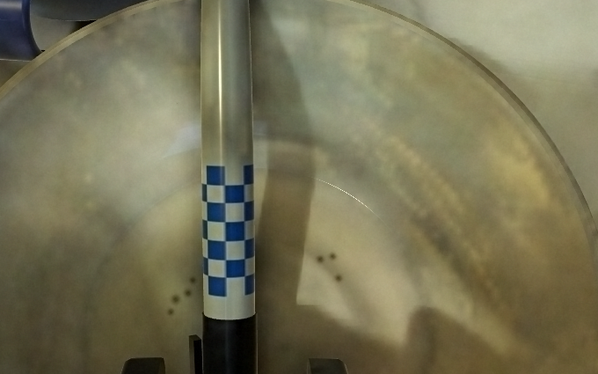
sensor-to-marker pen seen at [237, 260] distance: 0.172 m.
pixel [482, 8] z distance from camera: 0.232 m.
sensor-to-pixel [520, 316] distance: 0.178 m.
